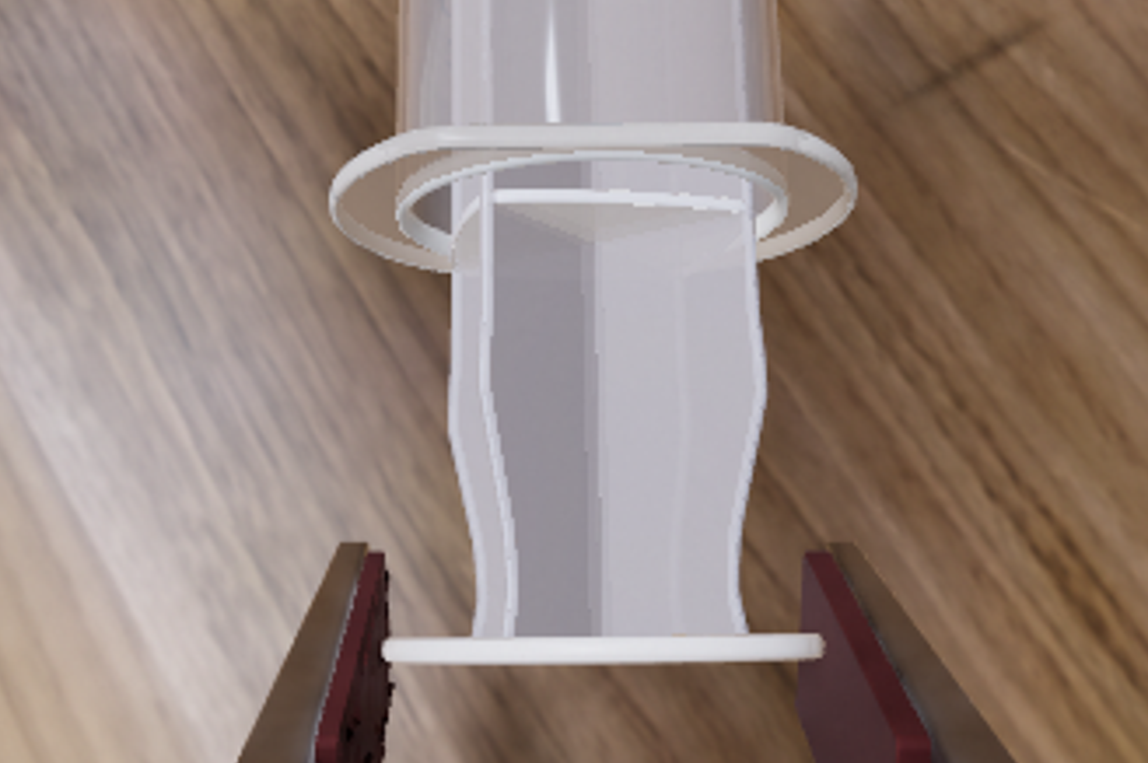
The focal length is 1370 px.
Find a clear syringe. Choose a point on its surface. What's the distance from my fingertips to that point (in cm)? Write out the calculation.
Where the fingertips would meet: at (597, 630), depth: about 16.5 cm
Clear syringe: at (610, 299), depth: about 16.2 cm
Forward = object depth - fingertip depth = 16.2 - 16.5 = -0.3 cm
Right of the fingertips: about 0.1 cm
Down from the fingertips: about -4.0 cm
Total distance = sqrt(forward^2 + right^2 + down^2) = sqrt((-0.3)^2 + 0.1^2 + (-4.0)^2) = 4.0 cm
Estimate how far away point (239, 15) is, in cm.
23.9
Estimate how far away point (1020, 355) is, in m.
0.22
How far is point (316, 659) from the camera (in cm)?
13.4
